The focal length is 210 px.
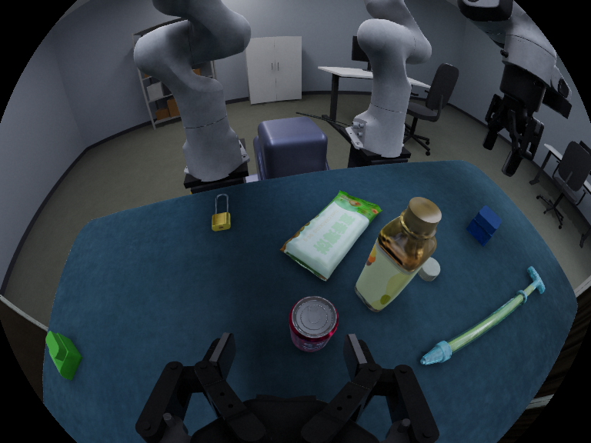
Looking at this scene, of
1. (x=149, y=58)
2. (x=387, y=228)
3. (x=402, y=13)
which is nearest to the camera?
(x=387, y=228)

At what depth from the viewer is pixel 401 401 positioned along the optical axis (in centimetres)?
7.4

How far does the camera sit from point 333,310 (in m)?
0.211

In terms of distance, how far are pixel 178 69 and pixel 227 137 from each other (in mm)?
202

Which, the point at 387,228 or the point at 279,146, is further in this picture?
the point at 279,146

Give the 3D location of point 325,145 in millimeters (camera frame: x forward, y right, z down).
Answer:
(651, 94, -242)

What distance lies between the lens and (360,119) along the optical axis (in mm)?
591

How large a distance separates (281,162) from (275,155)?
3.2 cm

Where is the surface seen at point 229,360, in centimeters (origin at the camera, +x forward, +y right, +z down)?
(12.8, -4.8, 10.1)

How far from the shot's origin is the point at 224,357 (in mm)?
118

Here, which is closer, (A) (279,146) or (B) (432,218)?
(B) (432,218)

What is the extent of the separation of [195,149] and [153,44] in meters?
0.266

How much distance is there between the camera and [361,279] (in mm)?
280

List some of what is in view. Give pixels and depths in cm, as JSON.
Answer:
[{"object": "red drink can", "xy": [309, 327], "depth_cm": 20.1}, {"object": "blue block", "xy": [490, 223], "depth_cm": 32.8}, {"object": "drink bottle", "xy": [403, 234], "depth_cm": 19.4}, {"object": "yellow padlock", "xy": [219, 222], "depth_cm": 39.2}]

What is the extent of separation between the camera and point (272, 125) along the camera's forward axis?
2.222 ft

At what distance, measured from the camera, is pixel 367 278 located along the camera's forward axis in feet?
0.864

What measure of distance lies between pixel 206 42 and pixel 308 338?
0.496m

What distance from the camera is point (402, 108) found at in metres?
0.476
